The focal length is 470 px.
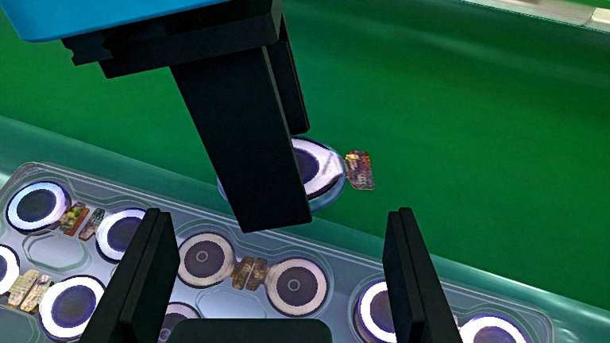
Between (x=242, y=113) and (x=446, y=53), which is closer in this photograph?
(x=242, y=113)

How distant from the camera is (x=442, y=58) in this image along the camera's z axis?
48.7cm

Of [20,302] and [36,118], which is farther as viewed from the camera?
[36,118]

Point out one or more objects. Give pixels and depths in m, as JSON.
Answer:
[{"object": "white rimmed disc", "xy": [29, 208], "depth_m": 0.347}, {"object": "blue-grey ring", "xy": [331, 193], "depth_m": 0.166}]

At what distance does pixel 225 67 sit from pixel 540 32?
1.629 ft

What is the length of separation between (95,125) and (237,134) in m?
0.35

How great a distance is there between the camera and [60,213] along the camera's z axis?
0.34 m

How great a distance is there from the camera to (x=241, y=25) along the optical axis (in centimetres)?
9.1

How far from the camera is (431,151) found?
421 mm

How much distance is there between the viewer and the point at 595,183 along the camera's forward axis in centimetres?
40.2

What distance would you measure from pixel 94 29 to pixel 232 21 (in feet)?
0.09

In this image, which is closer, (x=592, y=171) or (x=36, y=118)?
(x=592, y=171)

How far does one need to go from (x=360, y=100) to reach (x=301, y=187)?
1.064 ft

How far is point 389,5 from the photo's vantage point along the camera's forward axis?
0.54 meters

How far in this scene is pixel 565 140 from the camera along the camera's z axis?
0.43 meters

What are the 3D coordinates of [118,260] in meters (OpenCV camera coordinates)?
(-0.129, 0.061, 0.325)

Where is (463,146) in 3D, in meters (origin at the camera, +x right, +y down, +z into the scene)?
(0.143, -0.023, 0.424)

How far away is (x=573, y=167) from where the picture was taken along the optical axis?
16.18 inches
